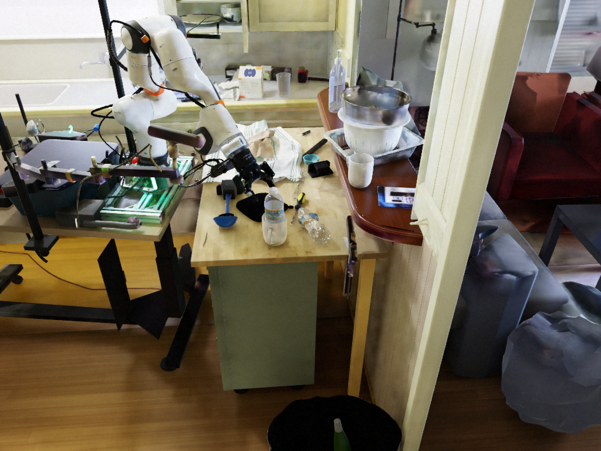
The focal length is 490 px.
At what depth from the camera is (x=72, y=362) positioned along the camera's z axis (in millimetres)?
2392

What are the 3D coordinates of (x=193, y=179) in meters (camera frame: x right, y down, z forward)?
(-0.664, -0.282, 3.027)

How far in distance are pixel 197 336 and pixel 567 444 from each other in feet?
5.782

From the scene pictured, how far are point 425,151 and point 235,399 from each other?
146.8cm

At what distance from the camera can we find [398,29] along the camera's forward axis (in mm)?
3068

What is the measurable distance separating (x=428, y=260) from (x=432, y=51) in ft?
6.280

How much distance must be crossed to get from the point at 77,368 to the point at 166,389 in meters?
0.470

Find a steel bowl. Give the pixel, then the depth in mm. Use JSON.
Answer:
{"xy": [374, 114], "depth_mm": 1673}

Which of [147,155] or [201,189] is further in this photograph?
[201,189]

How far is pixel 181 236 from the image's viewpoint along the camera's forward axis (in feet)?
10.698

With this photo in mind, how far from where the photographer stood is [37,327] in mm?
2581

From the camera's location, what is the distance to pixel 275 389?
227.6cm

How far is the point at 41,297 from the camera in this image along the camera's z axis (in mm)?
2769

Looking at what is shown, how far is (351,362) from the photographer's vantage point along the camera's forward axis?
6.908 feet

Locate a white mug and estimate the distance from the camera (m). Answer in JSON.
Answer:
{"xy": [365, 167], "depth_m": 1.610}

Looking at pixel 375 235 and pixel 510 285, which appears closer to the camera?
pixel 375 235

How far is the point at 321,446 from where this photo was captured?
1.782 meters

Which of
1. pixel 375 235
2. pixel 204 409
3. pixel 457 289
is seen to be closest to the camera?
pixel 457 289

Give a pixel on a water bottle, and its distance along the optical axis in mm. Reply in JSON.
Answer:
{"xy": [271, 213], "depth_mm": 1583}

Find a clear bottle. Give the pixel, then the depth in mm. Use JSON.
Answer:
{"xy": [314, 229], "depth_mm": 1648}

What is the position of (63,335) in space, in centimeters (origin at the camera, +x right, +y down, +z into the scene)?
(-123.2, 56.9, 253.9)
